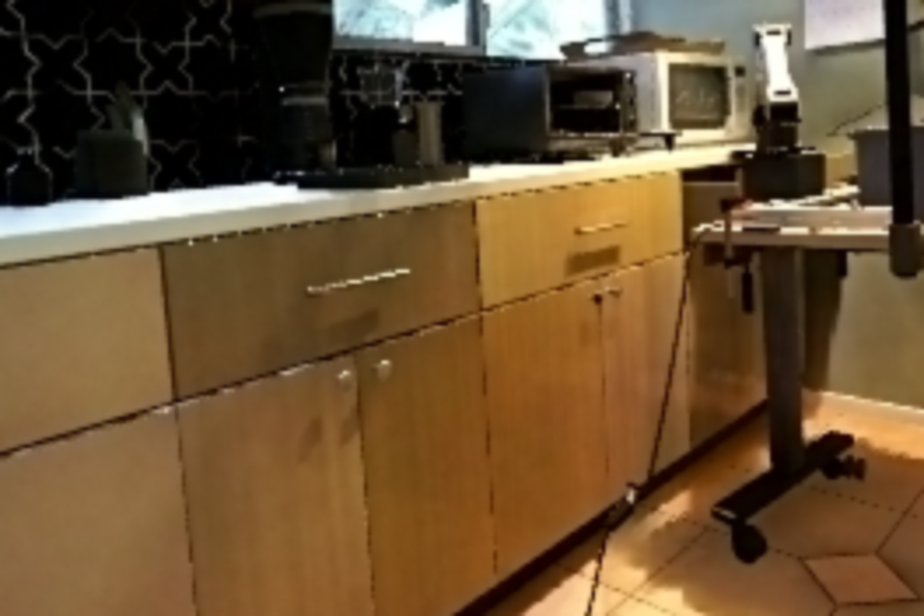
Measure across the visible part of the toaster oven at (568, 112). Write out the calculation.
True size ≈ 50.6 cm
Edge pixels: (462, 117), (636, 110)
Size in pixels = √((636 − 462)² + (117 − 110)²) = 174 px
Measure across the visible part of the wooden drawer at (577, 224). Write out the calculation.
True size ≈ 21.8 cm
Edge pixels: (572, 186), (586, 279)
Size in pixels = √((586 − 572)² + (279 − 186)²) = 94 px
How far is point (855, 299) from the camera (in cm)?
259.2
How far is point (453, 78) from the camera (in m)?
2.312
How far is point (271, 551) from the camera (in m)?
1.156
